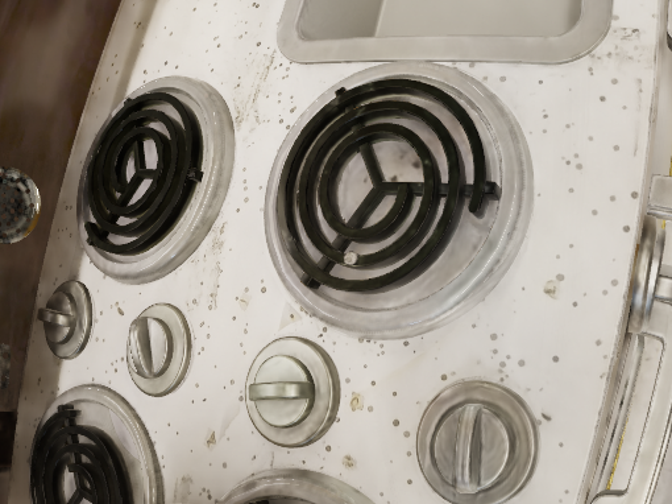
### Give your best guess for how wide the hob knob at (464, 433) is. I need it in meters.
0.035

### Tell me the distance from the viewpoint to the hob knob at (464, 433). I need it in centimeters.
23.0

